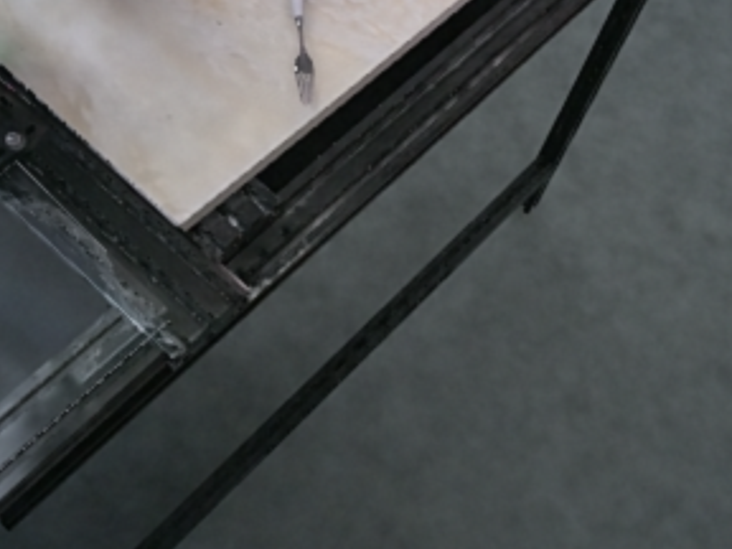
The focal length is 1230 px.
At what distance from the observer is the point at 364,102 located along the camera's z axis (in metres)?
1.244

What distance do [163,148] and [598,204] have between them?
1.108 m

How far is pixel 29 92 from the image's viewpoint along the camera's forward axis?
3.608ft

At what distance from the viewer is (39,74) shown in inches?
43.73

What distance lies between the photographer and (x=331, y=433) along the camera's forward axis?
5.908 feet

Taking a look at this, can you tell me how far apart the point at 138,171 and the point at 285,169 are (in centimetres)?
16.8

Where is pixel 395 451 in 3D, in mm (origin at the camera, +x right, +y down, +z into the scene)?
(43, 261, 1802)

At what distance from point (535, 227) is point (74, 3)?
1.031m

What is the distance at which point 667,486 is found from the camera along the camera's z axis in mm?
1836

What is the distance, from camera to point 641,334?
1.947 meters

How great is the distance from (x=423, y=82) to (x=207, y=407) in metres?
0.737

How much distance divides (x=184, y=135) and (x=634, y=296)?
106.9 centimetres

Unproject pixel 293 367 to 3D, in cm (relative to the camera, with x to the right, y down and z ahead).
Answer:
(-10.8, 13.9, 183.9)

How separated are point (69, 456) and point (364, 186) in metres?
0.367

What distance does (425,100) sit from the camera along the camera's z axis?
1.216 m

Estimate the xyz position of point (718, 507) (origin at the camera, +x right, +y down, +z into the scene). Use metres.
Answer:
(0.532, 0.352, 1.832)

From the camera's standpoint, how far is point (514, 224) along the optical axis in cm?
200.6

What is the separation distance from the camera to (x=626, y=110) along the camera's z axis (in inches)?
84.36
